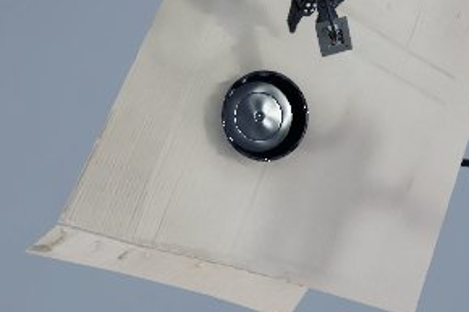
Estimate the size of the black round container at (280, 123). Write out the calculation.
Real size ≈ 14.1 cm
Edges: (233, 146), (295, 84)
Size in pixels = √((295 − 233)² + (146 − 84)²) = 88 px
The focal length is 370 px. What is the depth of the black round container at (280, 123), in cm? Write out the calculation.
Distance = focal length × real size / size in pixels = 370 × 14.1 / 88 = 59.3 cm
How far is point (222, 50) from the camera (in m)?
0.605
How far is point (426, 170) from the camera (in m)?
0.748
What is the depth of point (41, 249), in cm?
52.6
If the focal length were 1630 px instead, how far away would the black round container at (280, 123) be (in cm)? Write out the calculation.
Distance = focal length × real size / size in pixels = 1630 × 14.1 / 88 = 261.2 cm
